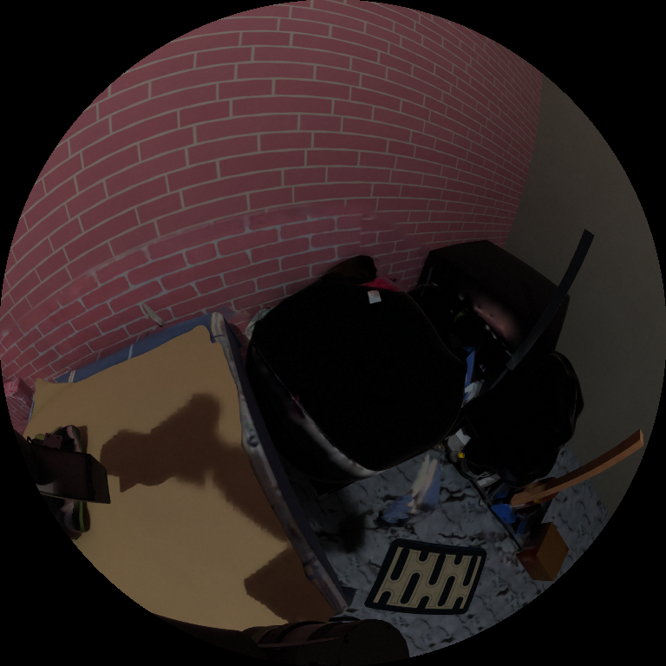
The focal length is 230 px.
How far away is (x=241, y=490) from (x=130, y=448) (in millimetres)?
217

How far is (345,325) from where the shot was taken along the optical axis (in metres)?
0.571

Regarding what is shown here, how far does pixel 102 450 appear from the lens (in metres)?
0.222

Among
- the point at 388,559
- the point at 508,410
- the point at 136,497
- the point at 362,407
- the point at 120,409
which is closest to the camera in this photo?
the point at 136,497

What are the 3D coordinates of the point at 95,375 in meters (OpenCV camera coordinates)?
(-0.548, 0.099, 0.322)

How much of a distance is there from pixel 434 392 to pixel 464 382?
0.127m

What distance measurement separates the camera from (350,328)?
57.2 cm

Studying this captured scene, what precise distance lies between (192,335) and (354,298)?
1.311ft

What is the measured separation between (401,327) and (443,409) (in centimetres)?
25.3

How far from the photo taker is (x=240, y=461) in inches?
10.66

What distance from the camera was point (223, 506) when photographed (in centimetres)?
22.1

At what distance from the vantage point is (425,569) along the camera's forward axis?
554 millimetres

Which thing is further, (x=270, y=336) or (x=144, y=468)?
(x=270, y=336)

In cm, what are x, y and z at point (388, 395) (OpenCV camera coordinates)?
(13.1, 15.0, 52.3)

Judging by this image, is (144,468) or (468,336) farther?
(468,336)

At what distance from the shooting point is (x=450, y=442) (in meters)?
0.853

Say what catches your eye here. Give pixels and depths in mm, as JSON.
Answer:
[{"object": "patterned floor rug", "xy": [407, 580], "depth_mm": 523}]

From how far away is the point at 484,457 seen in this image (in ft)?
2.112
